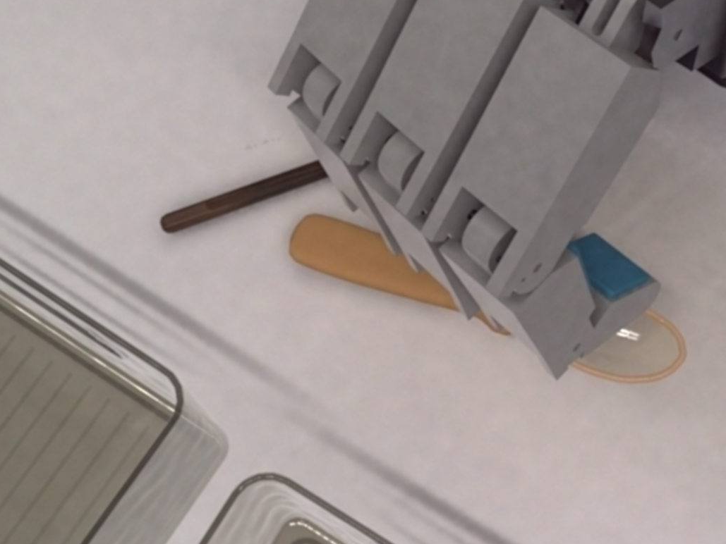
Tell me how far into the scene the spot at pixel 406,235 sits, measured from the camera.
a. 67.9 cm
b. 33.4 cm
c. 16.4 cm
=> b
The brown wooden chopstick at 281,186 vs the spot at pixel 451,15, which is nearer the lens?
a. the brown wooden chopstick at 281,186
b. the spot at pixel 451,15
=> b
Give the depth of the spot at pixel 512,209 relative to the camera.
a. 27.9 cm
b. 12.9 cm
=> a
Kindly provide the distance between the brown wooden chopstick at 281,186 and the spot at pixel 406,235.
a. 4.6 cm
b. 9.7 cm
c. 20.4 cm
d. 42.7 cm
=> b
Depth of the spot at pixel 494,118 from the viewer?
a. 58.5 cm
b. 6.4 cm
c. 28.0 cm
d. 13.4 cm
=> c
